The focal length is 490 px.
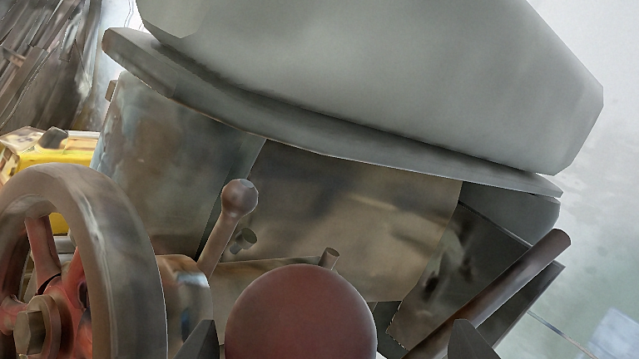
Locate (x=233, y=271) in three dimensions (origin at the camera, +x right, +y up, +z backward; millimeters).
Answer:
(-46, -49, -261)

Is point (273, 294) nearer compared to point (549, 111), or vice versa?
point (273, 294)

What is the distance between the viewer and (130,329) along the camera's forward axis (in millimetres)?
151

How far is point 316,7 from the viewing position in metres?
0.238

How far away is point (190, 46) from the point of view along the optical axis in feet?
0.835

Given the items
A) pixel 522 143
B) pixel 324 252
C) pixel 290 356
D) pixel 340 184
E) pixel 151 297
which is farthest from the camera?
pixel 522 143

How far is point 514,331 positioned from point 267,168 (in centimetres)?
72.8

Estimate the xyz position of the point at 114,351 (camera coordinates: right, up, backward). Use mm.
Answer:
(-62, -52, -148)

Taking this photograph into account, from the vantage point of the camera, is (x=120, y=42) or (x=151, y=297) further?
(x=120, y=42)

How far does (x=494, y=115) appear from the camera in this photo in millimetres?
396

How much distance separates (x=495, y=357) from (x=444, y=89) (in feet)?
0.804

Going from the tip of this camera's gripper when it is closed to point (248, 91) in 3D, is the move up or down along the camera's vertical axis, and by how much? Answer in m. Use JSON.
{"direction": "up", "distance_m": 0.089}

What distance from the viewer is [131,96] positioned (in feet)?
0.898

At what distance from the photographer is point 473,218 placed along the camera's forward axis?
1.733 feet

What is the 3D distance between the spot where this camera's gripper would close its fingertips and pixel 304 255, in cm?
25.0

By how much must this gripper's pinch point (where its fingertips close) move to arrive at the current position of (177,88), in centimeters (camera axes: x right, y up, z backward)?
(-7.4, 8.5, -11.4)

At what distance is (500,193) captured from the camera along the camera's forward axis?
534 millimetres

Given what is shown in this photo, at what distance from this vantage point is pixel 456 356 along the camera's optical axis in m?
0.121

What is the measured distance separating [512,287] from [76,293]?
0.243 metres

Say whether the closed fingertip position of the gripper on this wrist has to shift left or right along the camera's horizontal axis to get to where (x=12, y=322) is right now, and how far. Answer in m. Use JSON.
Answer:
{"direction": "left", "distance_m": 0.139}

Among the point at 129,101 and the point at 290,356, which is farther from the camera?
the point at 129,101

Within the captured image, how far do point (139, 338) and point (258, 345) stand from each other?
65mm

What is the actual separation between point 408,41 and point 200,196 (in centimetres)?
14.7

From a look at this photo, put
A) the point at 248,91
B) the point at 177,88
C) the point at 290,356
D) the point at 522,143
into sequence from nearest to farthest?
1. the point at 290,356
2. the point at 177,88
3. the point at 248,91
4. the point at 522,143

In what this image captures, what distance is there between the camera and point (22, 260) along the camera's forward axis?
23.1cm

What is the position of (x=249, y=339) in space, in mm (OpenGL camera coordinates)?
(-15, -35, -107)

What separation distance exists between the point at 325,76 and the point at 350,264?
8.87 inches
